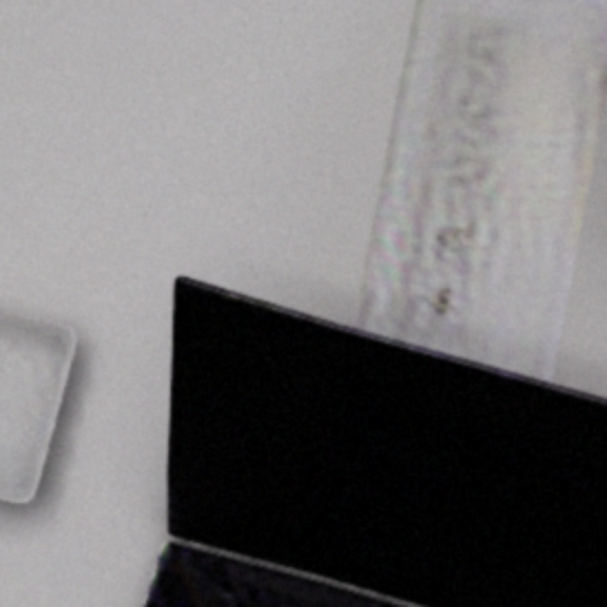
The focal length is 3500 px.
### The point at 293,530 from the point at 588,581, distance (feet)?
0.6

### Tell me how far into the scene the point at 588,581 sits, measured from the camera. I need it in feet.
6.3

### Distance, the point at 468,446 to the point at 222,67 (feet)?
1.1

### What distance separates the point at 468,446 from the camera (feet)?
6.1

